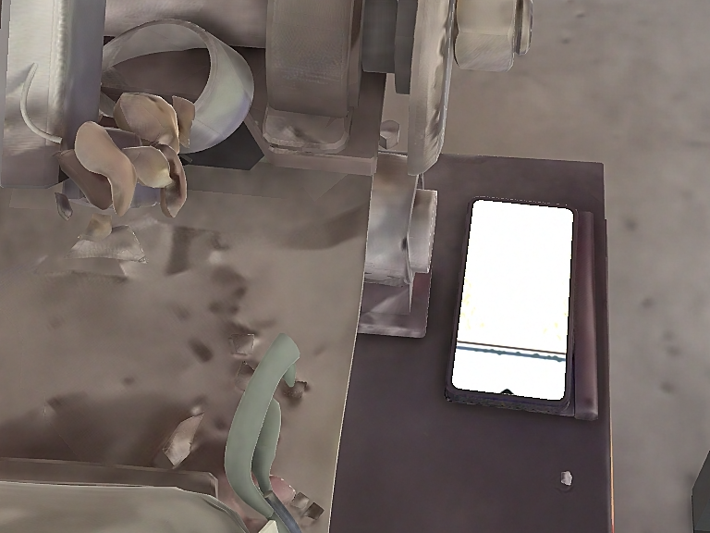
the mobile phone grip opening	4 in.
